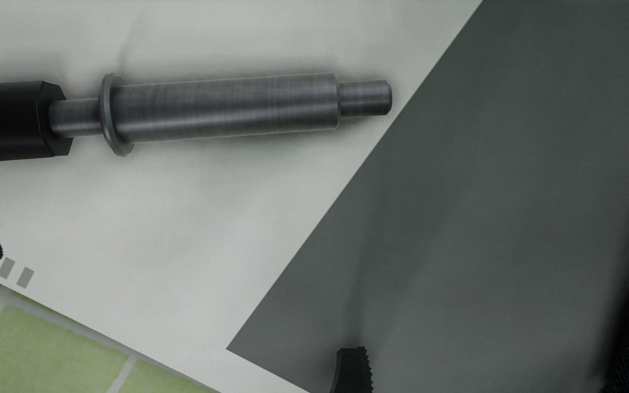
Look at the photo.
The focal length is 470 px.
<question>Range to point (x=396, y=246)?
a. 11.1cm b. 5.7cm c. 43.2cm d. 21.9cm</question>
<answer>a. 11.1cm</answer>
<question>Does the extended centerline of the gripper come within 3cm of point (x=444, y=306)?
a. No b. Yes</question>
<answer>b. Yes</answer>
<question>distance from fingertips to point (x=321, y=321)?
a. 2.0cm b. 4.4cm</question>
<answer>b. 4.4cm</answer>
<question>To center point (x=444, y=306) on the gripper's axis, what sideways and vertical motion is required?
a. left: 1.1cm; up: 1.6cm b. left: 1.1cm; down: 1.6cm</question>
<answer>a. left: 1.1cm; up: 1.6cm</answer>
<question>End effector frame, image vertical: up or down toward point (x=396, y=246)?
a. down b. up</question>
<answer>b. up</answer>
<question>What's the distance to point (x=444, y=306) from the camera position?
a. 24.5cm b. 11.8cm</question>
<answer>b. 11.8cm</answer>
